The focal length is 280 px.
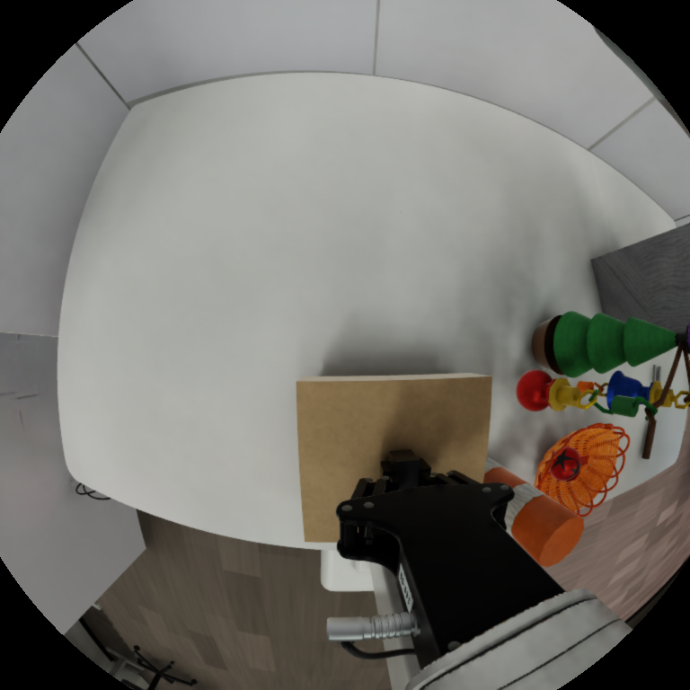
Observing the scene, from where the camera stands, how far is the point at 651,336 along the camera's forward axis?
0.111m

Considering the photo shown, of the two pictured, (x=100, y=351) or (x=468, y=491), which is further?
(x=100, y=351)

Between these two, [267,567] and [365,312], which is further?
[267,567]

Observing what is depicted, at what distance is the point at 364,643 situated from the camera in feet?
3.103

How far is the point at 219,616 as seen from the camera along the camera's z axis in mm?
922

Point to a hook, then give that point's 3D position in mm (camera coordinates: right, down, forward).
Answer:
(624, 408), at (176, 40, 109)

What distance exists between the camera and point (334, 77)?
25.6cm

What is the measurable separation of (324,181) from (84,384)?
0.368 metres

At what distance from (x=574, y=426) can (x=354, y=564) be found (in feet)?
2.363

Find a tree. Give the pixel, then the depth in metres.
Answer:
(559, 335), 0.203 metres

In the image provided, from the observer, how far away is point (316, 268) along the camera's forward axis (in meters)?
0.247

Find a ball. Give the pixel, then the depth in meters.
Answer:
(536, 400), 0.201 meters

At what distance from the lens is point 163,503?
234mm

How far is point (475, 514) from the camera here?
95 mm

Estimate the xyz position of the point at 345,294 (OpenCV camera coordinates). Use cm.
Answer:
(0.0, -4.6, 24.8)

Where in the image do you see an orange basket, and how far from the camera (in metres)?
[602, 473], 0.233 metres

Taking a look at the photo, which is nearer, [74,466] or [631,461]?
[74,466]

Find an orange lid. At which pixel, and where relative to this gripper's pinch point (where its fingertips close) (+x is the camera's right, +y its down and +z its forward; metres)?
(565, 528), offset (0.106, 0.033, -0.064)

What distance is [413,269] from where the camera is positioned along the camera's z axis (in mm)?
251

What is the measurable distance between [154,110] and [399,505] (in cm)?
55.4

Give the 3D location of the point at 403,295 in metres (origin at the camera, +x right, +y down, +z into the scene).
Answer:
(0.054, -0.046, 0.250)
